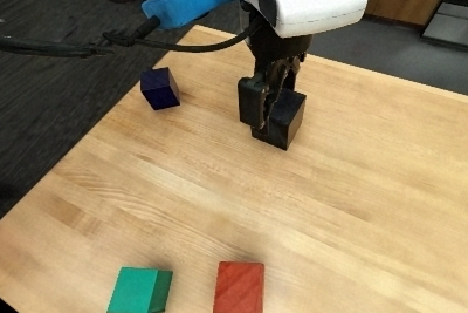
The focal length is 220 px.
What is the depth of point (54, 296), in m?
0.284
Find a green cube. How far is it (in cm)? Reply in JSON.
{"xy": [135, 284], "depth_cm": 24.7}
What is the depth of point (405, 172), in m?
0.346
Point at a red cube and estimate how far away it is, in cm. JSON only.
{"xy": [246, 284], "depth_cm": 23.7}
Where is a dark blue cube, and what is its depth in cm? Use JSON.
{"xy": [163, 93], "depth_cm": 39.5}
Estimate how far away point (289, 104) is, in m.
0.332
